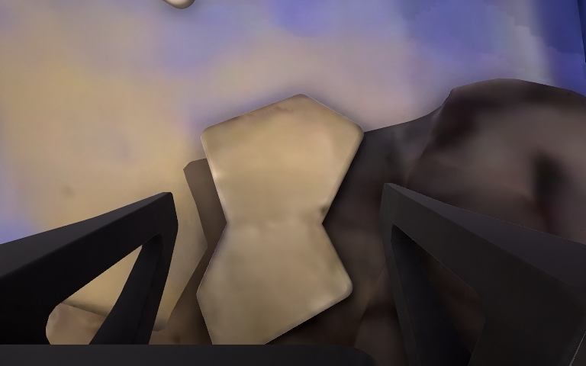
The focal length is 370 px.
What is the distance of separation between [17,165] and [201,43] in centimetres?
8.6

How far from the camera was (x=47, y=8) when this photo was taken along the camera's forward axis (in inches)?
5.81

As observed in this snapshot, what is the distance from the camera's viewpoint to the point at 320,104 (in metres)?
0.126

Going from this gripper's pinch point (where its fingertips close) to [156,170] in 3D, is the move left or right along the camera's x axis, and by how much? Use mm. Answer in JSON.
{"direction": "left", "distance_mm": 47}

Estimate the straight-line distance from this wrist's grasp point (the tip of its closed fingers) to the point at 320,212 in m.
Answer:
0.014

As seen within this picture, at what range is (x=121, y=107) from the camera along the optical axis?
0.142 meters

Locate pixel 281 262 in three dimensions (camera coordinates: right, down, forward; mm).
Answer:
(-4, 26, 121)

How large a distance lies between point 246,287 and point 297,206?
3.2 centimetres

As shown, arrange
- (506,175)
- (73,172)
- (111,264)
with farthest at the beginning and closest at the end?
(73,172) > (506,175) > (111,264)

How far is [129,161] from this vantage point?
0.140 m

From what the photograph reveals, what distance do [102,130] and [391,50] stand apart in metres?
0.114

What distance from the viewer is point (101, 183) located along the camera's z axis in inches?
5.54

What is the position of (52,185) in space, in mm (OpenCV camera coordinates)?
(-93, 1, 142)

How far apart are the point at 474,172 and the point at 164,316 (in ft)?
0.389

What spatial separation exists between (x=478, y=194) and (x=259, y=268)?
74 mm

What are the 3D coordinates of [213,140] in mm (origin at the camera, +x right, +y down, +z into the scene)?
(-27, -15, 127)

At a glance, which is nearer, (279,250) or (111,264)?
(111,264)

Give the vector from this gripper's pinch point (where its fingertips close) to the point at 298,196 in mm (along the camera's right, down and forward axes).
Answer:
(7, -3, 3)

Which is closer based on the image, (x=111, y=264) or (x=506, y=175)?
(x=111, y=264)

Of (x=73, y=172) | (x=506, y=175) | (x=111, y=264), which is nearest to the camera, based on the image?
(x=111, y=264)

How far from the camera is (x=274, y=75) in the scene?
0.456 ft

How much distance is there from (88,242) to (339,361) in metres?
0.057

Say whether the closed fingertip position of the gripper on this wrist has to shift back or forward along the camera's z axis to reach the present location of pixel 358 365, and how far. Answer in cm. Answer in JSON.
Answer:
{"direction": "back", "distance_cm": 8.2}

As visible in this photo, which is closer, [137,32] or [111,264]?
[111,264]

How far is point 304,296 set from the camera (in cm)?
12.0

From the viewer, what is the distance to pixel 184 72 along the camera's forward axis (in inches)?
5.57

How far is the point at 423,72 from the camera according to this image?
135 millimetres
